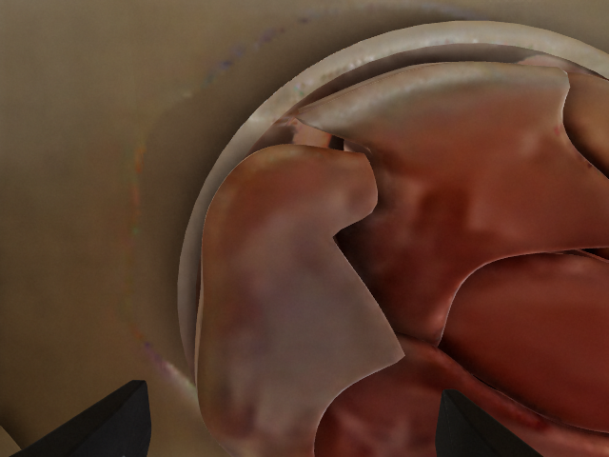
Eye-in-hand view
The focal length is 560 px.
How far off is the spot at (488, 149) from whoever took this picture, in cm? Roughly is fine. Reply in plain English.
Approximately 13 cm.
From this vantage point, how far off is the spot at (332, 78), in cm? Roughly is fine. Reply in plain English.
It's about 13 cm away.
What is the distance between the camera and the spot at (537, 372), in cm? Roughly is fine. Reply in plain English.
Depth: 15 cm.
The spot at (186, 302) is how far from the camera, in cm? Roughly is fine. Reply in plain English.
Looks like 15 cm.
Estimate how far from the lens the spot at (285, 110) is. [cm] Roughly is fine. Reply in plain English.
The depth is 13 cm.
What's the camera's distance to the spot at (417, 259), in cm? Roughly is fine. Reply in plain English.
Roughly 14 cm.
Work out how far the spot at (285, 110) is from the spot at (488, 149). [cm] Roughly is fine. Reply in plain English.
They're about 5 cm apart.
